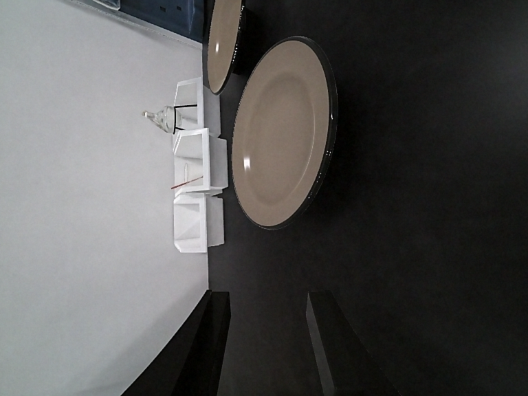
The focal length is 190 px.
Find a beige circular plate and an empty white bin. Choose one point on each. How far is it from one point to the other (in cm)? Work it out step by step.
Beige circular plate: at (282, 99), depth ≈ 25.2 cm
Empty white bin: at (196, 225), depth ≈ 70.8 cm
Offset across the image ≈ 36.6 cm
Depth offset = 70.8 − 25.2 = 45.6 cm
Straight-line distance = √(offset across the image² + depth offset²) = √(36.6² + 45.6²) = 58.5 cm
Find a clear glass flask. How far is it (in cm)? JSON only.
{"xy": [168, 113], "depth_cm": 56.7}
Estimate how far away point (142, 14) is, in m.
0.67
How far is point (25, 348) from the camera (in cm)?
47.9
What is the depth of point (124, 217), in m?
0.61
